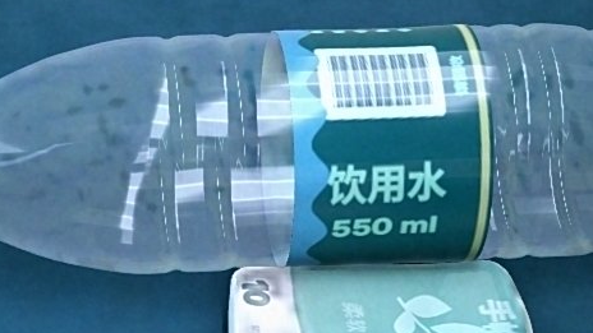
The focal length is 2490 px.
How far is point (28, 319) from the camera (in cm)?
67.8
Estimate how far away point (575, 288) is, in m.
0.696
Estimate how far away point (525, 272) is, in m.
0.700
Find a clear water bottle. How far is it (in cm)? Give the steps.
Position in the image: (254, 162)
Endpoints: (301, 30), (310, 265)
Span in the image = √((310 − 301)² + (265 − 30)²) = 235 px
Physical span ≈ 6.3 cm
Depth = focal length × physical span / span in the image = 2490 × 6.3 / 235 = 66.8 cm
